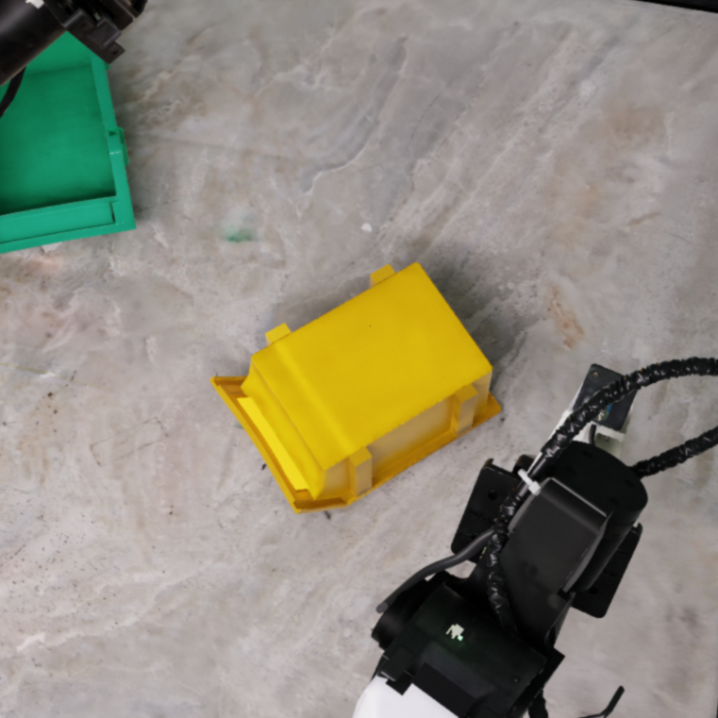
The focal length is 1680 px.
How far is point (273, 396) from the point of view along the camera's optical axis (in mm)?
1187

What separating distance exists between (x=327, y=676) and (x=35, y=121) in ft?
1.660

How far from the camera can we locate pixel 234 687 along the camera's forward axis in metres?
1.181

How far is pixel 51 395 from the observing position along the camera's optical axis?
1.262 m

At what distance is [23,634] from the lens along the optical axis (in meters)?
1.194

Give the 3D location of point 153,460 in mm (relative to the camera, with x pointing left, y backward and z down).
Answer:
(153, -1243, 76)

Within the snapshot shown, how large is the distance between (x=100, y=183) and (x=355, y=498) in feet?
1.082

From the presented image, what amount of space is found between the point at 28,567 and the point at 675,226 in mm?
560

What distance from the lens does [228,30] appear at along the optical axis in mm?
1383

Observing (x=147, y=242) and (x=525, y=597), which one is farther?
(x=147, y=242)

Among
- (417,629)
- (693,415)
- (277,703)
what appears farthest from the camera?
(693,415)

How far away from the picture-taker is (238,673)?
1.184 metres

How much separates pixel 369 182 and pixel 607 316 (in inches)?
8.51

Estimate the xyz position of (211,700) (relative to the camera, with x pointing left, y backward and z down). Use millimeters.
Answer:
(103, -1177, 240)

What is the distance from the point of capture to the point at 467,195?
1.327 meters

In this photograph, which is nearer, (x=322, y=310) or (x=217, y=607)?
(x=217, y=607)

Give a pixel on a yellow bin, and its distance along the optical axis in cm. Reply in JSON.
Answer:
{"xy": [375, 351], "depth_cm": 119.1}

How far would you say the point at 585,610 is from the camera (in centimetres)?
100.1
